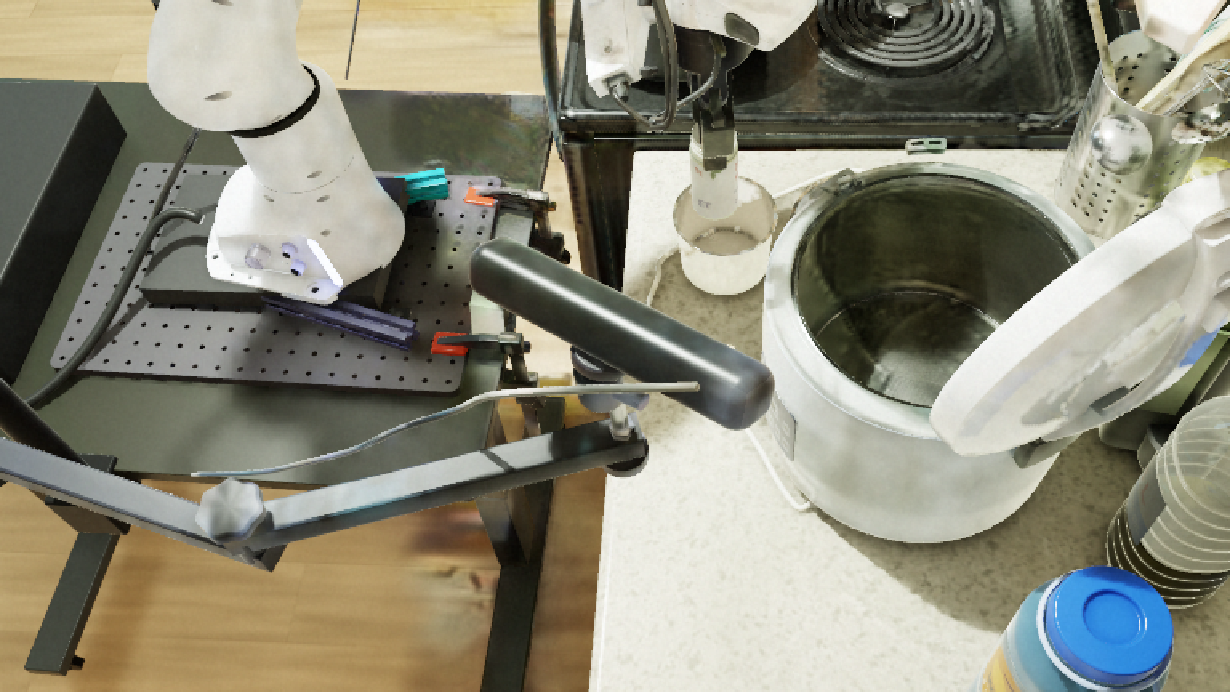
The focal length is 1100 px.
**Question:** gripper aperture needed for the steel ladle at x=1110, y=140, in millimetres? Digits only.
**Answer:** 53

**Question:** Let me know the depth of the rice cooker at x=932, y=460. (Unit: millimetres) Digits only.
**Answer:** 841

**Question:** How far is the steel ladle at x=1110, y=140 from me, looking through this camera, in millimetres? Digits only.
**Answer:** 988

